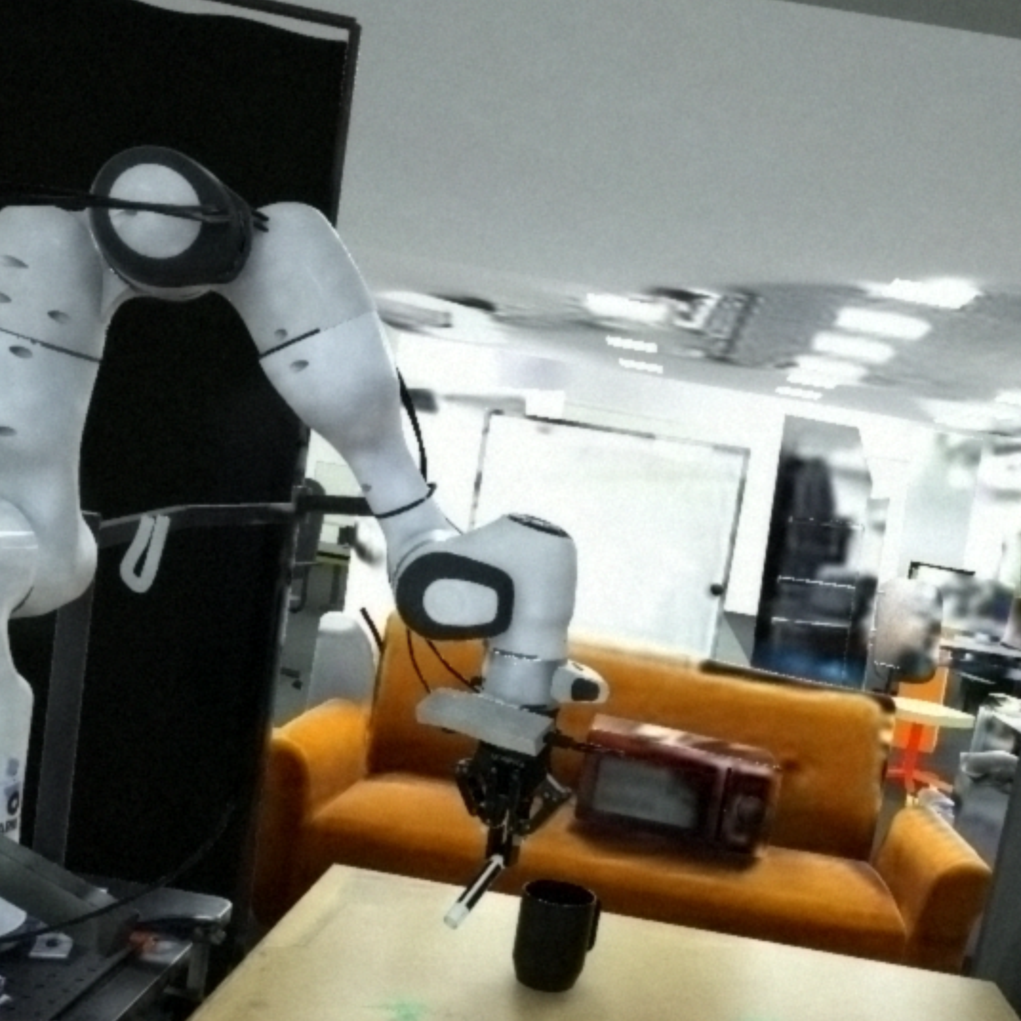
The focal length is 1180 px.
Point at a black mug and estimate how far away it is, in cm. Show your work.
Position in the image: (547, 951)
Opposite edges: (546, 992), (564, 882)
Span in the image = sqrt((564 - 546)**2 + (992 - 882)**2) = 111 px
Actual span ~ 12.6 cm
Depth = focal length * actual span / span in the image = 1180 * 12.6 / 111 = 133.9 cm
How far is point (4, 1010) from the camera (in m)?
1.003
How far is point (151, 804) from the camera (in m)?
2.347
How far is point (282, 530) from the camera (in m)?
2.272
